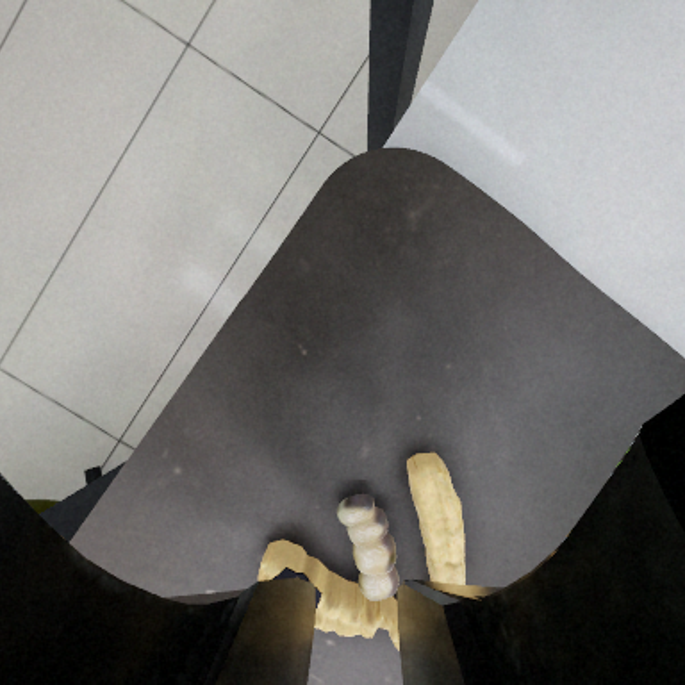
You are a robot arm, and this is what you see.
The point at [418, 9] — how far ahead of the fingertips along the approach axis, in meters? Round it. About 0.21 meters.
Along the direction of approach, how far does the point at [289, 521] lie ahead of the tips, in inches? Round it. Around 1 inch forward.
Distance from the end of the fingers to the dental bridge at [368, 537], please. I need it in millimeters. Around 18 millimeters, I'd say.
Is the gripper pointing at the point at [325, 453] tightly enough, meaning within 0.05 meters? Yes
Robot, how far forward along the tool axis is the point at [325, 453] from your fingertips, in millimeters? About 26 millimeters, forward only.
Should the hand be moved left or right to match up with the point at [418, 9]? Hmm, right.
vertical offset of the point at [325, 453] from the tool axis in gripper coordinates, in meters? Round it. The gripper should go 0.02 meters up.
